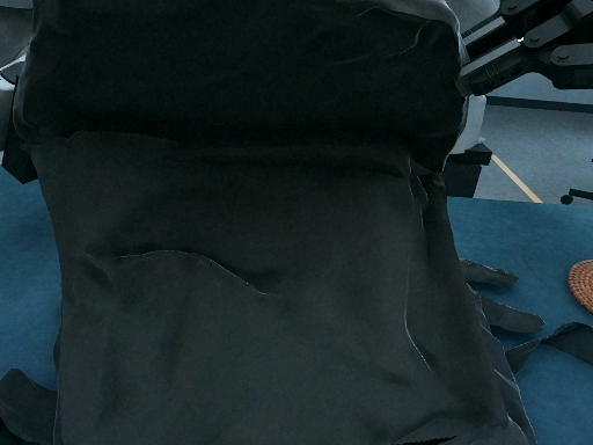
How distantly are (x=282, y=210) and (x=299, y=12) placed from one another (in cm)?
14.5

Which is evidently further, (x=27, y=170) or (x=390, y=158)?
(x=27, y=170)

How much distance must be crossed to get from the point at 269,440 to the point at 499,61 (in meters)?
0.249

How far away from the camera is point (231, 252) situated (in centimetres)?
32.7

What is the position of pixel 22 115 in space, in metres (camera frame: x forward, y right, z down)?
(0.287, -0.162, -0.063)

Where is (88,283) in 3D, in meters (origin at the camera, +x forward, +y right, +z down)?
(0.277, -0.118, 0.035)

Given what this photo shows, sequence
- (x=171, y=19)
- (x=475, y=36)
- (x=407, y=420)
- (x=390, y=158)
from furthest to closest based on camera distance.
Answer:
(x=390, y=158) > (x=407, y=420) > (x=475, y=36) > (x=171, y=19)

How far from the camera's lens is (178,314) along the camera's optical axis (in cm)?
28.7

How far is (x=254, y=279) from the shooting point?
327 mm

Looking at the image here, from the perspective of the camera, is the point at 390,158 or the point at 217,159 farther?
the point at 390,158

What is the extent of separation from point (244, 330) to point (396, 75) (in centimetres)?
17.6

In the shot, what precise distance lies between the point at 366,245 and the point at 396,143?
82 millimetres

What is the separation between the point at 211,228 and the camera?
12.85 inches

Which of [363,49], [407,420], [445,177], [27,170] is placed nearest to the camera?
[363,49]

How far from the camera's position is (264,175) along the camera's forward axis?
33.8 cm

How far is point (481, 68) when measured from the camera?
0.275m

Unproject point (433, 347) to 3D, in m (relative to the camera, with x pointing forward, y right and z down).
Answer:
(0.336, 0.095, 0.086)

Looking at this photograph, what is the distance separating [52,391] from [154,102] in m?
0.201

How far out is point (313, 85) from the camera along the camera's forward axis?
1.001ft

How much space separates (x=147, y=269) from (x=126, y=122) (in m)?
0.101

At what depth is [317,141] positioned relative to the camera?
0.338 m

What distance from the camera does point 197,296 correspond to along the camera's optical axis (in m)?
0.290

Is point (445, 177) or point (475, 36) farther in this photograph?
point (445, 177)
